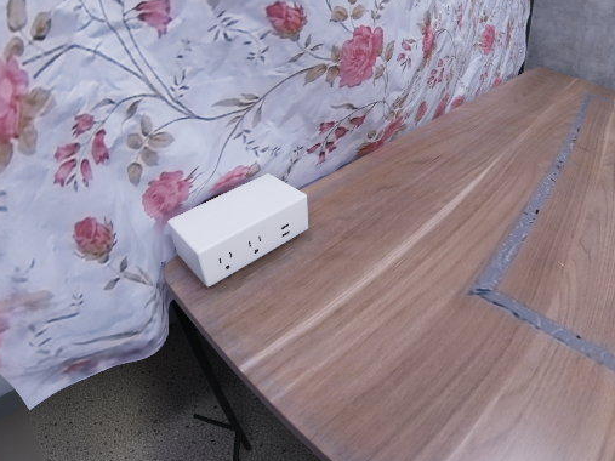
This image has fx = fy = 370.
The white socket box length?
A) 15 centimetres
B) 7 centimetres
C) 4 centimetres
A)
